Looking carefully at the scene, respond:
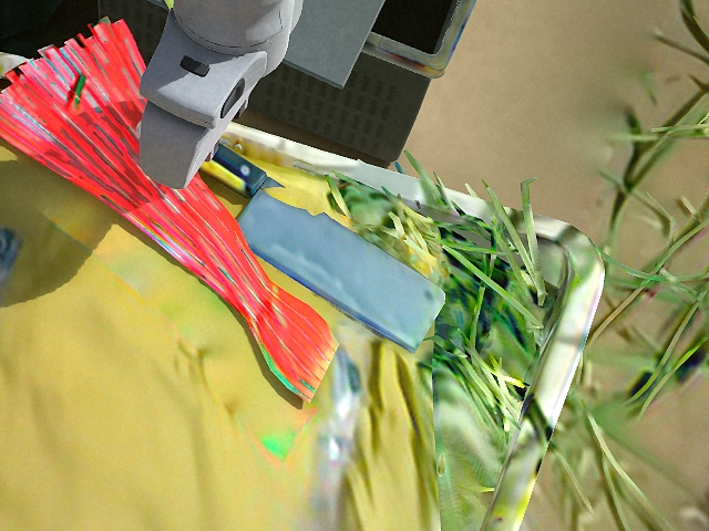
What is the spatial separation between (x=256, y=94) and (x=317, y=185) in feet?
1.218

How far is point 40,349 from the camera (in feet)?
5.705

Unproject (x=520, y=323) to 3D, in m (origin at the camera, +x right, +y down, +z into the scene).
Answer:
(0.134, 0.047, 1.842)

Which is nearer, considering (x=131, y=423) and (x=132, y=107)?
(x=131, y=423)

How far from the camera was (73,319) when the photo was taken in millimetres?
1750

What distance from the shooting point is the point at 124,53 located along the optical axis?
6.206 feet

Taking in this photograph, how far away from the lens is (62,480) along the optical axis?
1.710 metres

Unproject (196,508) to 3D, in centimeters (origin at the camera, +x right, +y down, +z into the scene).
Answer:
(-11.9, 18.3, 171.3)

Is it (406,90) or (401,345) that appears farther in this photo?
(406,90)

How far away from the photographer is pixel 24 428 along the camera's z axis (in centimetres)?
171.8

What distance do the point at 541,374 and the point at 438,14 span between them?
0.589 metres

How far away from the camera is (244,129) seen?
1.876 meters

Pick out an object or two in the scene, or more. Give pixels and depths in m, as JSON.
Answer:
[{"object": "steel cleaver", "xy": [349, 263], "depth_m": 1.822}, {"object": "leafy greens", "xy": [471, 373], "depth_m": 1.798}]

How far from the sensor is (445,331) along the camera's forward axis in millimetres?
1820

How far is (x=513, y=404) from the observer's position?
1.807 meters

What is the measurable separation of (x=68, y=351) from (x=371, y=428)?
0.786 ft

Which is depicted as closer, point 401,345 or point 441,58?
point 401,345

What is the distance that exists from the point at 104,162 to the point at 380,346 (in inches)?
10.50
